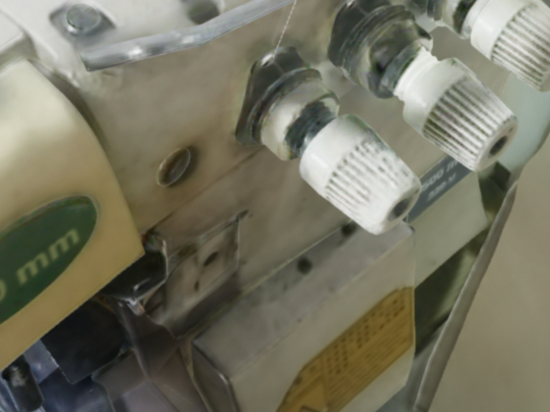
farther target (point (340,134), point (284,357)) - point (284,357)
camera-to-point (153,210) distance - 28.1 cm
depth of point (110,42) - 25.2 cm
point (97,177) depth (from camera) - 24.9 cm
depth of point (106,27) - 25.3 cm
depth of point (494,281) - 45.8 cm
